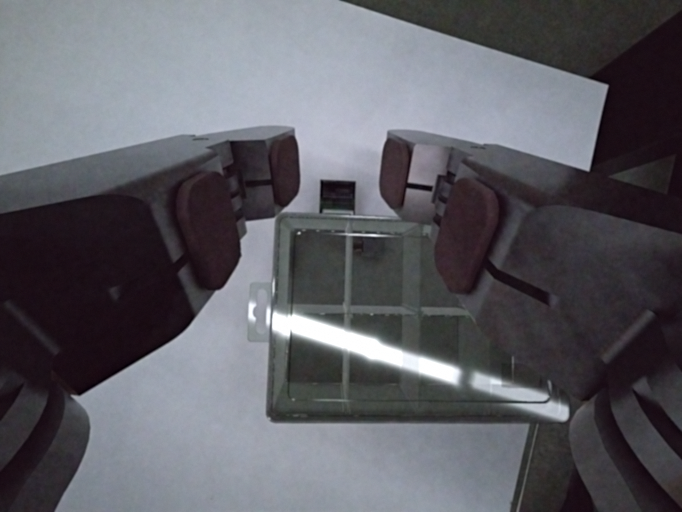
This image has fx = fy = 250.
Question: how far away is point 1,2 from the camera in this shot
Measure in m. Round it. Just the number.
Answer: 0.20

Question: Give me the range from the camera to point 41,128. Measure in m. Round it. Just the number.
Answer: 0.20

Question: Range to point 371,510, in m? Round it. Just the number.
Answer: 0.20

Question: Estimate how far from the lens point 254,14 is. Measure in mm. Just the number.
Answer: 214

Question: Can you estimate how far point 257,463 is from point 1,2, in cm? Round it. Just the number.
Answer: 43

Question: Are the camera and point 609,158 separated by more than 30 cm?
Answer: Yep

